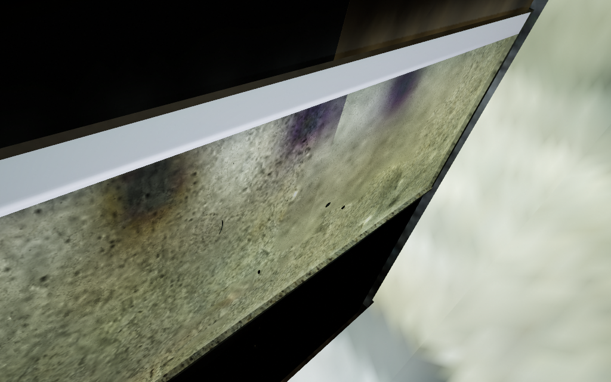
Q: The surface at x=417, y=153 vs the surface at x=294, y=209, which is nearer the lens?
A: The surface at x=294, y=209
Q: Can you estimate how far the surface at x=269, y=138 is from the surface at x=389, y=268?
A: ~1408 mm
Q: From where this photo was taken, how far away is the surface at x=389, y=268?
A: ~1848 mm
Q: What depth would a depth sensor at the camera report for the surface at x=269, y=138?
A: ~579 mm
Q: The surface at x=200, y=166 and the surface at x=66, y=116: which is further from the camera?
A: The surface at x=200, y=166
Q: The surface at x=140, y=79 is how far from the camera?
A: ~369 mm
